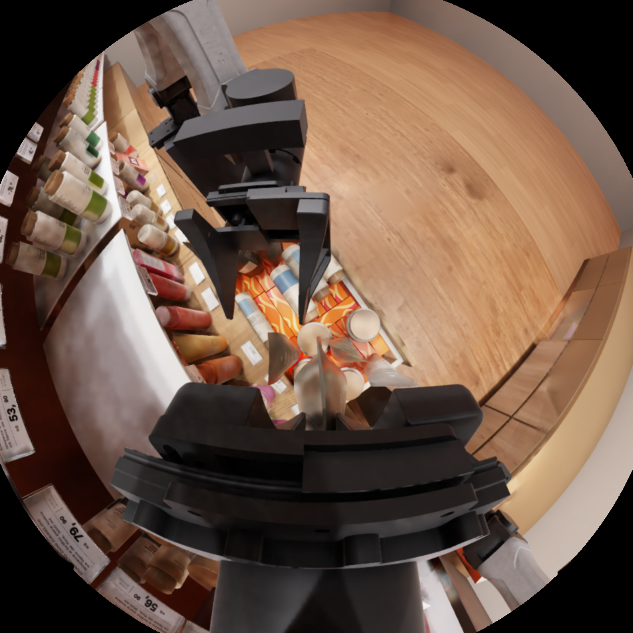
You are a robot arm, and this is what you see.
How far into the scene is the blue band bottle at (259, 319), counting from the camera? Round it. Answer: The depth is 0.61 meters.
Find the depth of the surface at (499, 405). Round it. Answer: 0.94 meters from the camera.
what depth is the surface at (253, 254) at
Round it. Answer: Around 0.58 meters.
